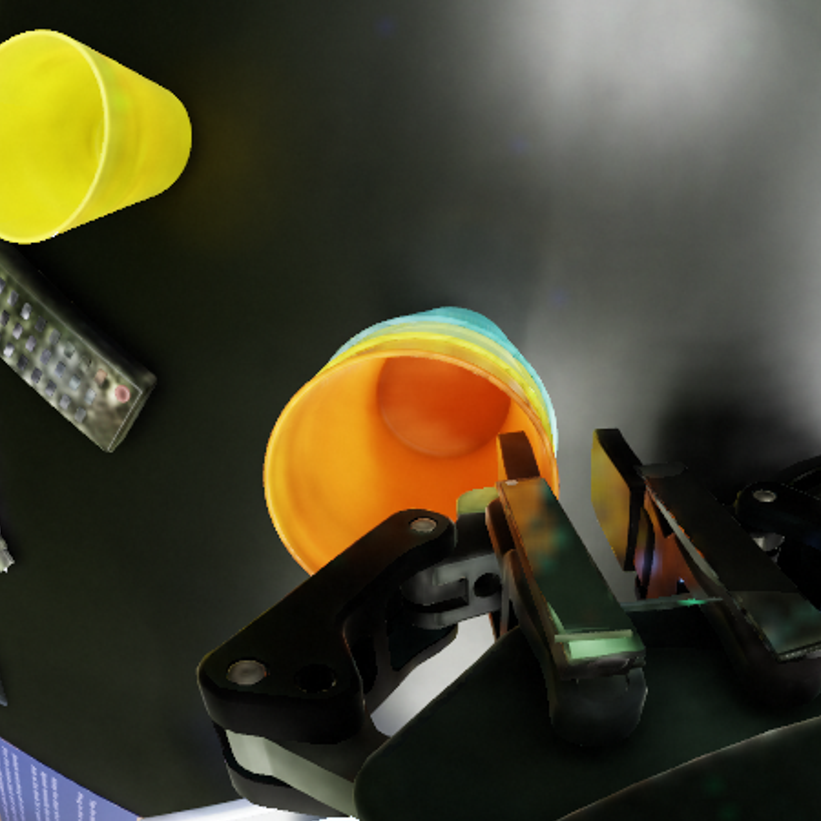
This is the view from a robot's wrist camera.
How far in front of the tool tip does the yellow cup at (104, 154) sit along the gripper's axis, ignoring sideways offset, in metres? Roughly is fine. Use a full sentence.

Counting only the direction the gripper points, the yellow cup at (104, 154) is ahead of the jaw tips by 0.04 m.

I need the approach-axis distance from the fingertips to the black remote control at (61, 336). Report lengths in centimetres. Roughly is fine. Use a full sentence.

Along where the gripper points, the separation between its tips and the black remote control at (61, 336) is 12 cm.

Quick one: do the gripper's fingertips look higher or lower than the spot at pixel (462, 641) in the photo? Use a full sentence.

The gripper's fingertips are higher in the photo.

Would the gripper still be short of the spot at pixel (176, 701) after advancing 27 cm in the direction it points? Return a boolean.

false

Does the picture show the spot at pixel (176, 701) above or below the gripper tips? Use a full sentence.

In the picture, the spot at pixel (176, 701) is below the gripper tips.

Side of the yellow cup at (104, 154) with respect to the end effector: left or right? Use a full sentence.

Horizontally, the yellow cup at (104, 154) is offset from the gripper to the left.

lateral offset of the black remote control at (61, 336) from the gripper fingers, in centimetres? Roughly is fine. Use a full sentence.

I need to move sideways to line up with the black remote control at (61, 336), and the move is 21 cm left.

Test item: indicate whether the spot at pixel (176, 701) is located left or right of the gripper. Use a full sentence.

The side of the gripper that the spot at pixel (176, 701) is on is the left.

